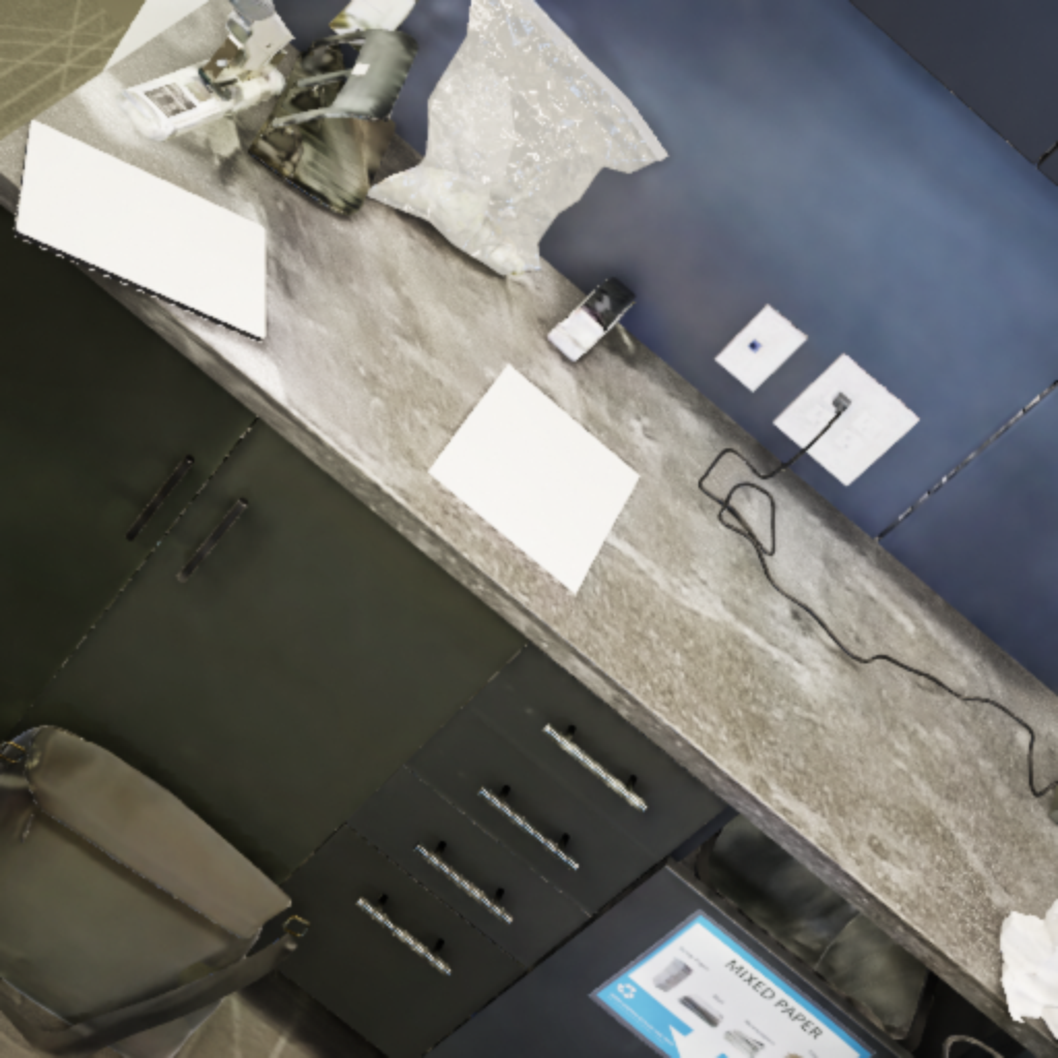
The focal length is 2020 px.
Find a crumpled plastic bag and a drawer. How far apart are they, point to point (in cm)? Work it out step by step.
Crumpled plastic bag: pixel (519, 106), depth ≈ 257.4 cm
Drawer: pixel (484, 782), depth ≈ 246.5 cm
Difference in the image plane ≈ 84.8 cm
Depth difference = 257.4 − 246.5 = 10.9 cm
Distance = √(difference in the image plane² + depth difference²) = √(84.8² + 10.9²) = 85.5 cm
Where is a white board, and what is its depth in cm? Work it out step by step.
Pixel: (205, 242)
Opposite edges: (20, 176), (264, 282)
Size in pixels = √((264 − 20)² + (282 − 176)²) = 266 px
Real size ≈ 30.0 cm
Depth = focal length × real size ÷ size in pixels = 2020 × 30.0 ÷ 266 = 227.8 cm
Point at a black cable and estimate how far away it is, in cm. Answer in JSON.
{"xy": [728, 507], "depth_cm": 264.6}
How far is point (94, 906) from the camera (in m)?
2.58
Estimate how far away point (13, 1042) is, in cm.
256.6
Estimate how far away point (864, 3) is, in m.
2.13
